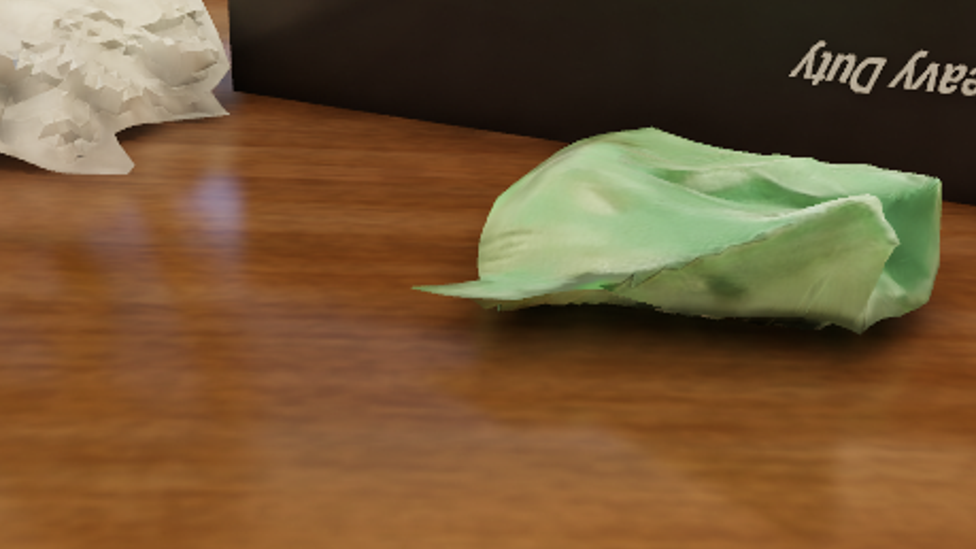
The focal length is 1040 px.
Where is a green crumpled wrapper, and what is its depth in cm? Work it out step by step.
Location: (583, 213)
Edges: (489, 215), (939, 241)
Size in pixels = √((939 − 489)² + (241 − 215)²) = 451 px
Actual size ≈ 8.4 cm
Distance from the camera = focal length × actual size / size in pixels = 1040 × 8.4 / 451 = 19.4 cm
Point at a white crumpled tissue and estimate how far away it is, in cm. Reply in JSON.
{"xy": [13, 84], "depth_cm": 24.6}
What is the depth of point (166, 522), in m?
0.133
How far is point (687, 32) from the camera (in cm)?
26.2
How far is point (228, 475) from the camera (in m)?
0.143
